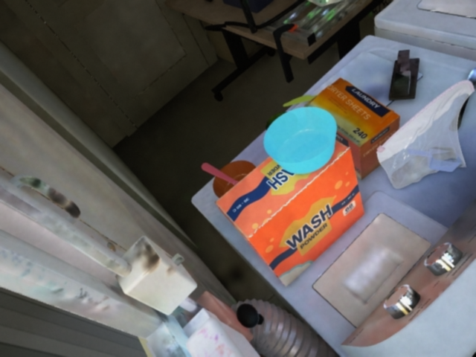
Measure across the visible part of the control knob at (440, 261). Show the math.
Actual size ≈ 5.0 cm
Endpoints: (431, 271), (455, 246)
Size in the image = √((455 - 431)² + (271 - 246)²) = 35 px
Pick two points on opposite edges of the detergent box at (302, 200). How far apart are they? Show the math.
Actual size ≈ 22.5 cm
Endpoints: (249, 245), (352, 158)
Size in the image = √((352 - 249)² + (245 - 158)²) = 135 px
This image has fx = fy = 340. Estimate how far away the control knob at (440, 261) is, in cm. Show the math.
Distance = focal length × actual size / size in the image = 340 × 5.0 / 35 = 48.6 cm
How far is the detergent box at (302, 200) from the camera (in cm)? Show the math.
Distance = focal length × actual size / size in the image = 340 × 22.5 / 135 = 56.7 cm
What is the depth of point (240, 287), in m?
1.71
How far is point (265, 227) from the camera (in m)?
0.54
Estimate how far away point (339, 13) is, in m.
1.30
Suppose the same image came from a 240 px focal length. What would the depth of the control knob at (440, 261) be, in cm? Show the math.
Distance = focal length × actual size / size in the image = 240 × 5.0 / 35 = 34.3 cm
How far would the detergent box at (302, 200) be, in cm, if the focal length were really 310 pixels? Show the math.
Distance = focal length × actual size / size in the image = 310 × 22.5 / 135 = 51.7 cm
